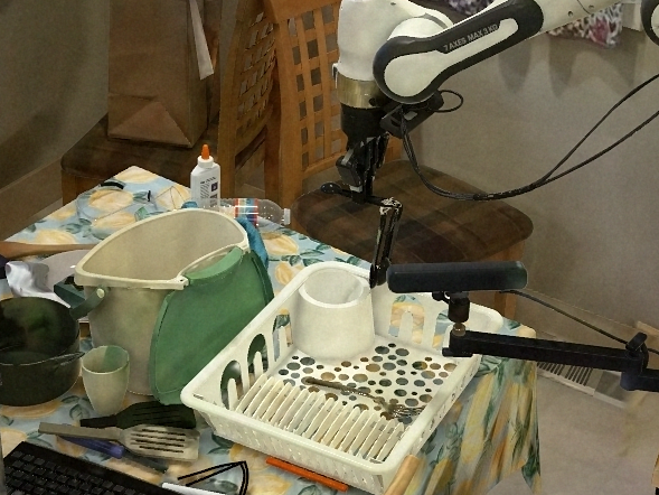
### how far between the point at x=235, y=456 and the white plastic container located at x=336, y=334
29cm

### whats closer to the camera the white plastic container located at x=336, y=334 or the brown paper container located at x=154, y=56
the white plastic container

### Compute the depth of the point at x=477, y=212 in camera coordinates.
353cm

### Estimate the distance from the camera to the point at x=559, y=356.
195cm

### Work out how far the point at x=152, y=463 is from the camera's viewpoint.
230cm

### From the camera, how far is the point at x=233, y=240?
247cm

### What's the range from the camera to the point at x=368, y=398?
245cm

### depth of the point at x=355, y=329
252cm

